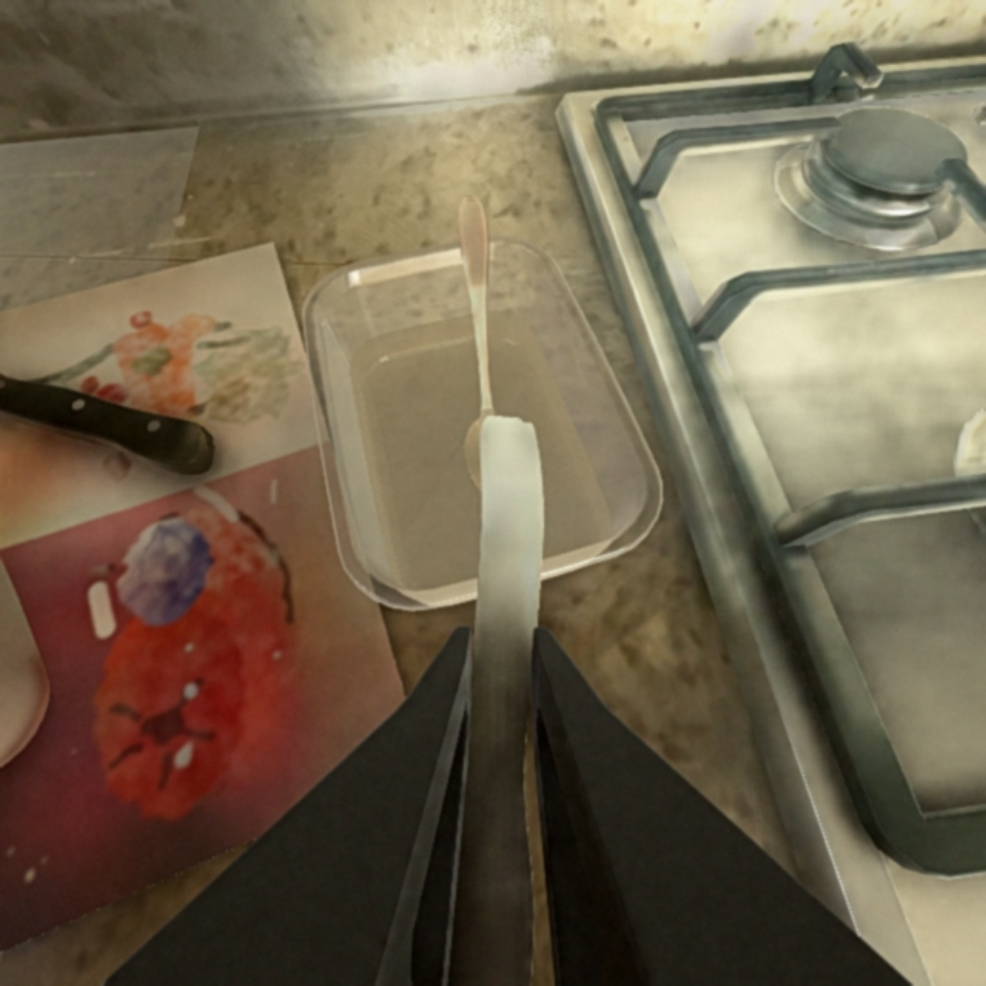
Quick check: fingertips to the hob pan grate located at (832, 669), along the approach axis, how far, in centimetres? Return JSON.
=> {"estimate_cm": 4.2}
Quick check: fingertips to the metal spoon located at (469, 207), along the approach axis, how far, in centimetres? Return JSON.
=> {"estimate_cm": 16.2}
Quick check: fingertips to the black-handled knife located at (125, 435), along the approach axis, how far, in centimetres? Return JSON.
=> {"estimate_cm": 12.5}
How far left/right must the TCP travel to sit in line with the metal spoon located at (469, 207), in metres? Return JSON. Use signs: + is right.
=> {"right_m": -0.014}
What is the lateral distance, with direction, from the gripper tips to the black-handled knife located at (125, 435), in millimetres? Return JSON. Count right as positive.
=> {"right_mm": -165}
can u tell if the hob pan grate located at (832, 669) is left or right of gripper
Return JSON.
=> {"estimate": "right"}
